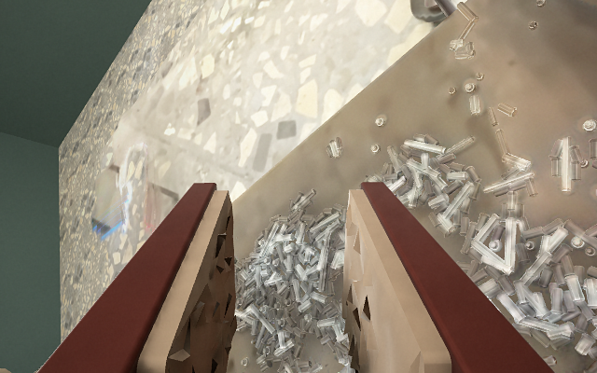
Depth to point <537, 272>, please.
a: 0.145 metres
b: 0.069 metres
a
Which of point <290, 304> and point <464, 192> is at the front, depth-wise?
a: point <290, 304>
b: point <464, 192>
b
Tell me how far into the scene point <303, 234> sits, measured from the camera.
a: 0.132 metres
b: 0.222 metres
b
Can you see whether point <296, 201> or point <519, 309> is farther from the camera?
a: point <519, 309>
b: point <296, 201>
b
